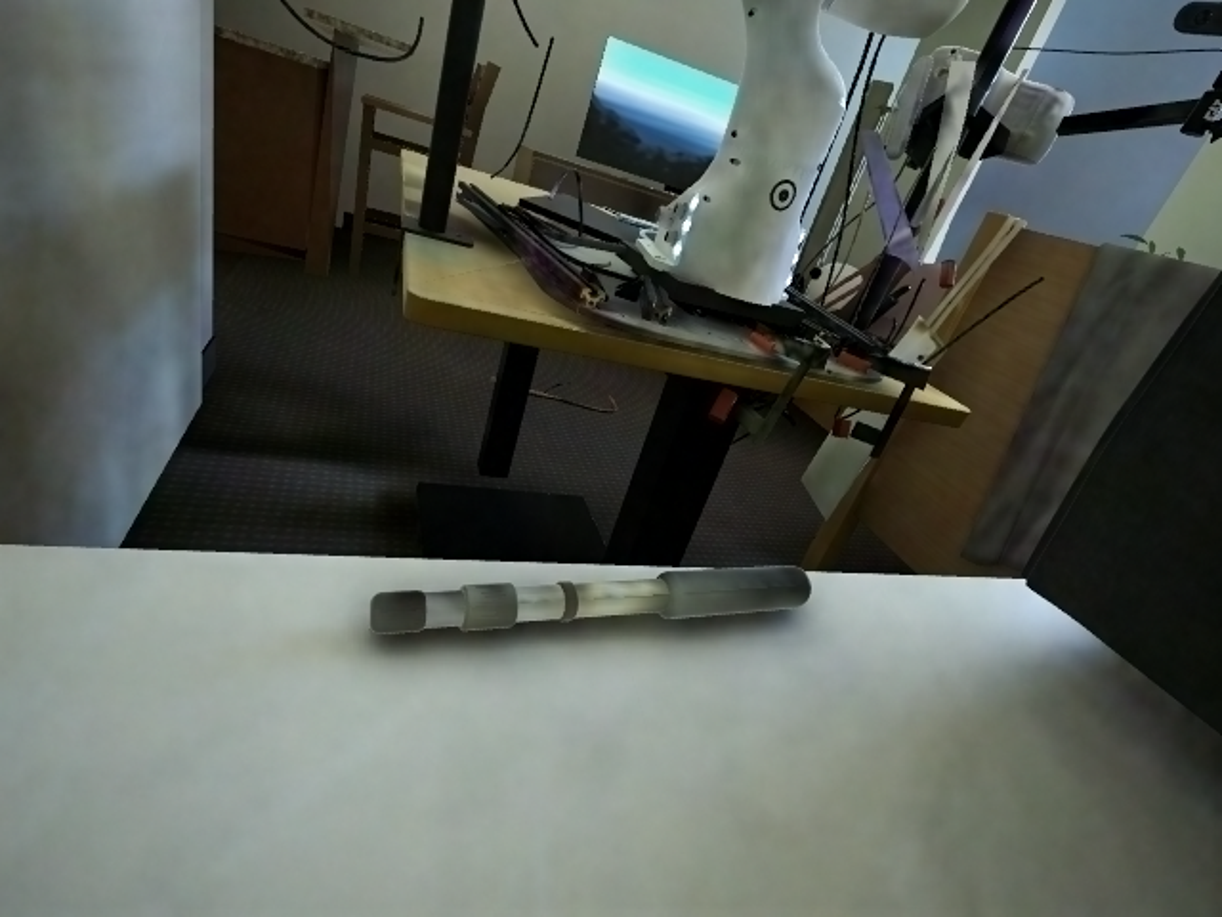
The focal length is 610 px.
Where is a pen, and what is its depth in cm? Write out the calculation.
Pixel: (440, 608)
Opposite edges: (368, 614), (668, 593)
Span in the image = √((668 − 368)² + (614 − 593)²) = 301 px
Real span ≈ 8.4 cm
Depth = focal length × real span ÷ span in the image = 610 × 8.4 ÷ 301 = 17.0 cm
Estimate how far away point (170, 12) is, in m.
1.08
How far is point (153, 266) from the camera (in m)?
1.14
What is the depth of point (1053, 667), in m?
0.23
